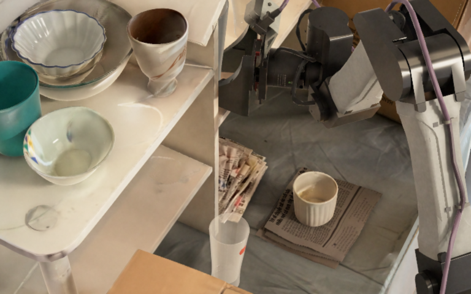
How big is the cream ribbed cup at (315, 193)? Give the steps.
True span ~ 9.4 cm
Endpoints: (315, 171), (315, 226)
Apparent span = 226 - 171 = 55 px
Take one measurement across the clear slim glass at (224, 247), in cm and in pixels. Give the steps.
True span ~ 5.4 cm
Endpoints: (210, 245), (244, 252)
Apparent span = sqrt((244 - 210)**2 + (252 - 245)**2) = 35 px
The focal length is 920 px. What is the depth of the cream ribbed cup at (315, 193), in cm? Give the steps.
Depth = focal length * true span / apparent span = 920 * 9.4 / 55 = 157.2 cm
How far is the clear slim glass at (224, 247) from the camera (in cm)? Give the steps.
Depth = focal length * true span / apparent span = 920 * 5.4 / 35 = 141.9 cm
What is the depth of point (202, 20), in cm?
120.6
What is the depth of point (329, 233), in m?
1.563
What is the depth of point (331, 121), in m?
1.284
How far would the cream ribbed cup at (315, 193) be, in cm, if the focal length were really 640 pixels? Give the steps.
Depth = focal length * true span / apparent span = 640 * 9.4 / 55 = 109.4 cm
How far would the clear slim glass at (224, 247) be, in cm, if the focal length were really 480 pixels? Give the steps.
Depth = focal length * true span / apparent span = 480 * 5.4 / 35 = 74.1 cm
